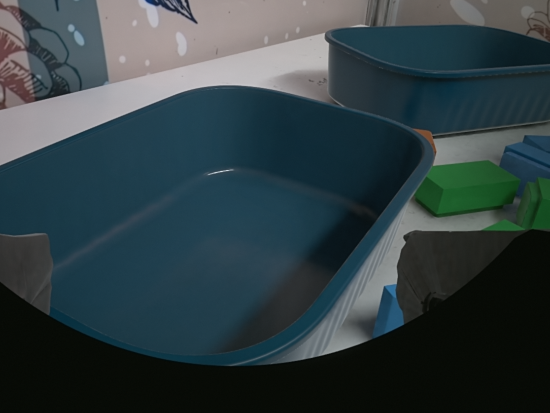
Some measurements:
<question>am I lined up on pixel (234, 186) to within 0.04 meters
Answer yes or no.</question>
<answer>No.</answer>
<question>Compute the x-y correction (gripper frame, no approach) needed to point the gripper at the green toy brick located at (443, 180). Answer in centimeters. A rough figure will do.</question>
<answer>Shift 14 centimeters to the right and 5 centimeters down.</answer>
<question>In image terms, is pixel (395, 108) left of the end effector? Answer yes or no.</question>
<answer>No.</answer>
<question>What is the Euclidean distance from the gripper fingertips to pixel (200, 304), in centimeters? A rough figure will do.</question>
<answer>Around 18 centimeters, I'd say.</answer>
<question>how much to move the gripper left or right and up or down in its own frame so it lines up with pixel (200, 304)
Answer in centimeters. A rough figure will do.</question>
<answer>In the end effector's frame, pointing the fingers straight at pixel (200, 304) calls for a shift of 2 centimeters to the left and 9 centimeters down.</answer>
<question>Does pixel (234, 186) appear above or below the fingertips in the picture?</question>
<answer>Pixel (234, 186) appears above the fingertips in the picture.</answer>
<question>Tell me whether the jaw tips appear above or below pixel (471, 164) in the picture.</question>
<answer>The jaw tips appear below pixel (471, 164) in the picture.</answer>
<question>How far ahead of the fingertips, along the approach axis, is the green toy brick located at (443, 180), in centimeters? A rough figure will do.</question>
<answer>Around 26 centimeters forward.</answer>
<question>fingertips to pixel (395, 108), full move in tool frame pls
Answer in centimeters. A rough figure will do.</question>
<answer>The hand-frame displacement from the fingertips to pixel (395, 108) is 14 centimeters to the right, 2 centimeters down and 38 centimeters forward.</answer>
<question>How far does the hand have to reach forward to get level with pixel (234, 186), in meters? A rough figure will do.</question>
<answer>Looks like 0.28 meters.</answer>
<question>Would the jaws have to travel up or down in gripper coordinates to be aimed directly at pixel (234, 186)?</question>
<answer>In the end effector's frame, the vertical direction toward pixel (234, 186) is down.</answer>
